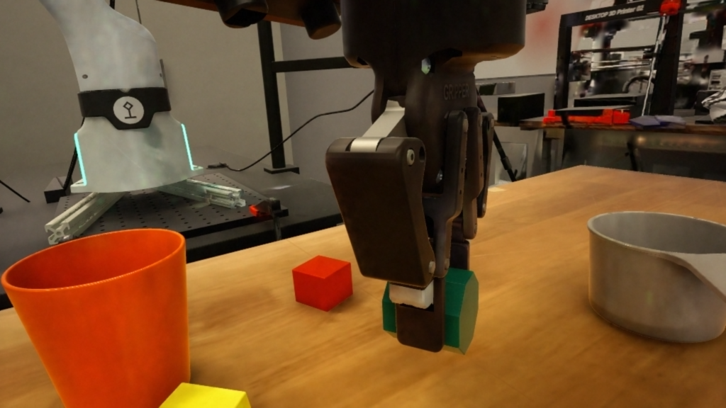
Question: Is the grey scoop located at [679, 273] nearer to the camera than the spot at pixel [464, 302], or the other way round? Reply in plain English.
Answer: The spot at pixel [464, 302] sits closer.

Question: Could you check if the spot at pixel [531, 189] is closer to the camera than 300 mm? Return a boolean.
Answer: false

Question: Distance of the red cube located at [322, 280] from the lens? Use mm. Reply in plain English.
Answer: The depth is 295 mm.

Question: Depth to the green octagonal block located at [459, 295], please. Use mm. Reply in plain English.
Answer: That's 184 mm.

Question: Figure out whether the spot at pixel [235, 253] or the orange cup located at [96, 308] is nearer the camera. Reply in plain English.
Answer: The orange cup located at [96, 308] is closest.

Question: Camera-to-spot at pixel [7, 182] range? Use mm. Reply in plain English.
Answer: About 1071 mm.

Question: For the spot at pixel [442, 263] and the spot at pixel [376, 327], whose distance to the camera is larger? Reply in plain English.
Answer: The farther one is the spot at pixel [376, 327].

